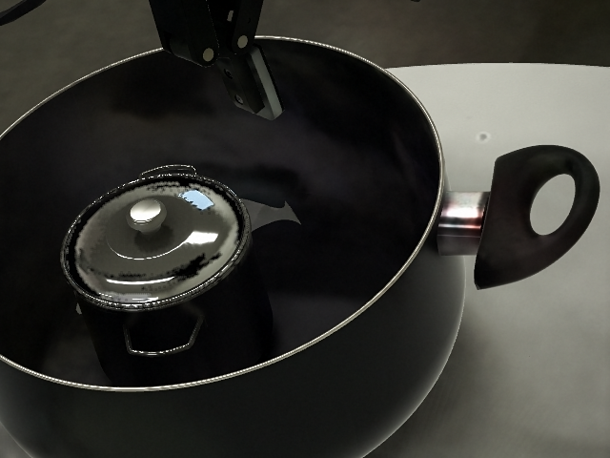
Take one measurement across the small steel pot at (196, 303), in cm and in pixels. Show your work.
Real size ~ 8.9 cm
Endpoints: (93, 345), (263, 277)
Size in pixels = sqrt((263 - 93)**2 + (345 - 277)**2) = 183 px
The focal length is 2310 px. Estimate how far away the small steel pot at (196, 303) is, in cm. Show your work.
Distance from the camera = focal length * real size / size in pixels = 2310 * 8.9 / 183 = 112.3 cm
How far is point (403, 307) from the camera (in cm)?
102.9
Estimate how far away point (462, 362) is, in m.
1.130
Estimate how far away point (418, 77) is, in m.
1.303
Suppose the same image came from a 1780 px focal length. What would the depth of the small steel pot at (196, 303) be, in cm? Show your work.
Distance from the camera = focal length * real size / size in pixels = 1780 * 8.9 / 183 = 86.6 cm
